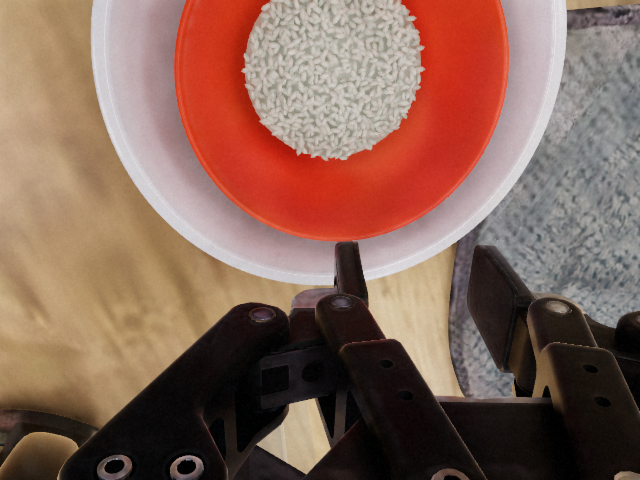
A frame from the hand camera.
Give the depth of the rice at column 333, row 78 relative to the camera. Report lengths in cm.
20.3 centimeters from the camera.
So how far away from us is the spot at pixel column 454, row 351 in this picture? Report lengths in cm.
The depth is 29.2 centimeters.
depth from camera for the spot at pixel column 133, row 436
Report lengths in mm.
About 85 millimeters from the camera.
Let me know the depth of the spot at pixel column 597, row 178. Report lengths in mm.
About 256 millimeters.
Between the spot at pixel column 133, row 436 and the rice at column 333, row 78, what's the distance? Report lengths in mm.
~152 millimeters
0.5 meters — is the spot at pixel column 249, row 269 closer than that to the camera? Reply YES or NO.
YES
